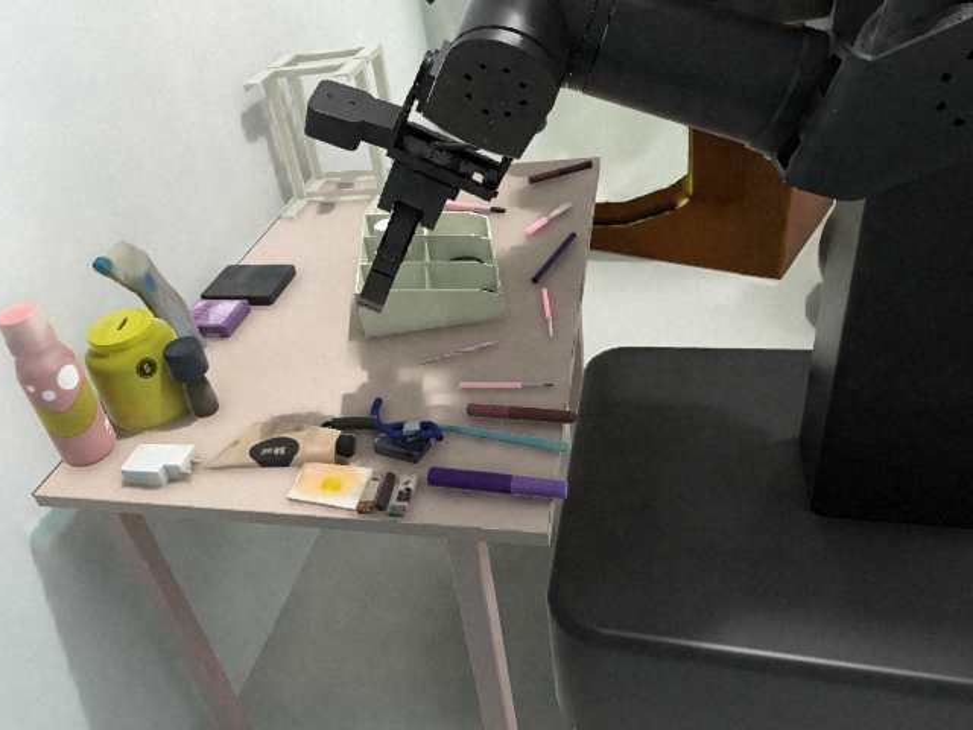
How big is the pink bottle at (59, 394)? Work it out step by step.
Real span ≈ 18.4 cm
Edge pixels: (14, 304), (94, 463)
Span in the image = sqrt((94 - 14)^2 + (463 - 304)^2) = 178 px
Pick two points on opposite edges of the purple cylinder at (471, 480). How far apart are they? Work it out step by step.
Real span ≈ 7.5 cm
Edge pixels: (427, 476), (510, 484)
Span in the image = sqrt((510 - 427)^2 + (484 - 476)^2) = 83 px
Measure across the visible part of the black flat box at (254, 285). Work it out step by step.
Real span ≈ 11.4 cm
Edge pixels: (209, 285), (287, 285)
Span in the image = 287 - 209 = 78 px
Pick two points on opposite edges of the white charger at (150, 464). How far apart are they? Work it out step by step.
Real span ≈ 7.2 cm
Edge pixels: (123, 464), (196, 464)
Span in the image = 196 - 123 = 73 px
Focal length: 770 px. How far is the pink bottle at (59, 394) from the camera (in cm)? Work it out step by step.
Distance from the camera = focal length * real span / span in the image = 770 * 18.4 / 178 = 79.6 cm
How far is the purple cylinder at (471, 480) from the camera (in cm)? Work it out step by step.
Distance from the camera = focal length * real span / span in the image = 770 * 7.5 / 83 = 69.6 cm
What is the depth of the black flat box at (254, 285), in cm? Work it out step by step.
Distance from the camera = focal length * real span / span in the image = 770 * 11.4 / 78 = 112.5 cm
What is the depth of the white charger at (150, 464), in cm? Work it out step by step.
Distance from the camera = focal length * real span / span in the image = 770 * 7.2 / 73 = 75.9 cm
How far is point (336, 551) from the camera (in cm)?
146.6
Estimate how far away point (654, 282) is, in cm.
202.6
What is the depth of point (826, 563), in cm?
88.0
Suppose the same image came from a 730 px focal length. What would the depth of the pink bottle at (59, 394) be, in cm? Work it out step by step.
Distance from the camera = focal length * real span / span in the image = 730 * 18.4 / 178 = 75.5 cm
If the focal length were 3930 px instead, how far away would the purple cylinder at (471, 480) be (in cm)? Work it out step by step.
Distance from the camera = focal length * real span / span in the image = 3930 * 7.5 / 83 = 355.1 cm
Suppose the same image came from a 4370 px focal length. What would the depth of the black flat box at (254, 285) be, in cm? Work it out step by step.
Distance from the camera = focal length * real span / span in the image = 4370 * 11.4 / 78 = 638.7 cm
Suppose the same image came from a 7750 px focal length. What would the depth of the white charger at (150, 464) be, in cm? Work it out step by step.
Distance from the camera = focal length * real span / span in the image = 7750 * 7.2 / 73 = 764.4 cm
